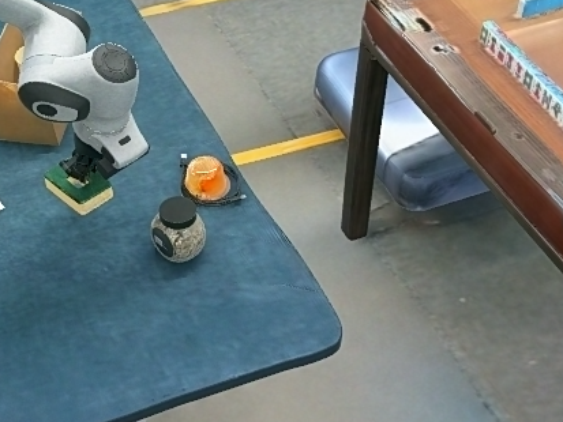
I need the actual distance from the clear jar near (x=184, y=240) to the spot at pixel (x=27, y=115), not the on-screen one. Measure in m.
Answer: approx. 0.44 meters
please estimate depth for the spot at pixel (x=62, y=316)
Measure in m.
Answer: approx. 1.79 meters
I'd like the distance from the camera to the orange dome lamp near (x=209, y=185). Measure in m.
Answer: approx. 1.99 meters
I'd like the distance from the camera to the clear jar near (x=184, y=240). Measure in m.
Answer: approx. 1.84 meters
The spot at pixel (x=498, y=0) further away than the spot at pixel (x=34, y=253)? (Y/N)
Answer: Y
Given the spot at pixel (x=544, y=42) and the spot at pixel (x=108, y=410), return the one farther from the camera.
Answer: the spot at pixel (x=544, y=42)
